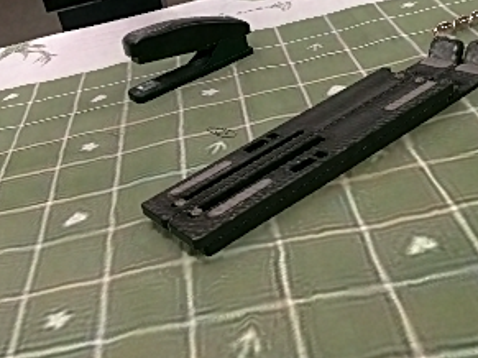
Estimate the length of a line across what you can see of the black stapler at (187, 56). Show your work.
Actual span ~ 5.5 cm
Opposite edges: (171, 19), (197, 78)
Span in pixels = sqrt((197 - 171)**2 + (78 - 19)**2) = 64 px
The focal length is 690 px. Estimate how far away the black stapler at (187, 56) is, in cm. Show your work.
Depth = focal length * actual span / span in pixels = 690 * 5.5 / 64 = 59.3 cm
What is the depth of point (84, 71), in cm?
70.1
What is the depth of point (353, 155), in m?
0.427
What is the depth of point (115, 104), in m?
0.607
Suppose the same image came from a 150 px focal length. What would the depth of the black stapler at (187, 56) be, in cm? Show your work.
Depth = focal length * actual span / span in pixels = 150 * 5.5 / 64 = 12.9 cm
